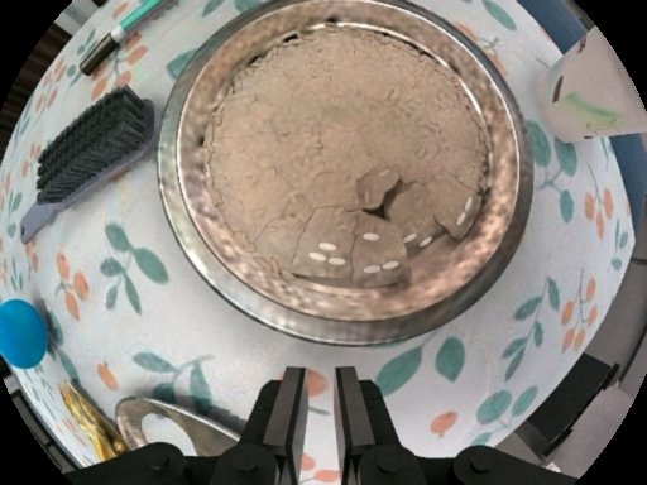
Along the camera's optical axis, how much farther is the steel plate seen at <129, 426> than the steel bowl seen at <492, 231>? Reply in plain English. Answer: The camera's distance to the steel plate seen at <129, 426> is greater than its distance to the steel bowl seen at <492, 231> by 3.3 cm.
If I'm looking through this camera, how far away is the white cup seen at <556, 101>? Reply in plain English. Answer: Seen from the camera, the white cup seen at <556, 101> lies at a depth of 7.9 cm.
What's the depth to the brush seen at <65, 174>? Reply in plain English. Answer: From where the picture was taken, the brush seen at <65, 174> is about 6.7 cm away.
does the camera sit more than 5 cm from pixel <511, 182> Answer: Yes
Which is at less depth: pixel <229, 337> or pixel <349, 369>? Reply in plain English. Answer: In the depth comparison of pixel <229, 337> and pixel <349, 369>, the closer one is pixel <349, 369>.
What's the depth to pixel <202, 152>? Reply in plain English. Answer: Seen from the camera, pixel <202, 152> lies at a depth of 7.2 cm.
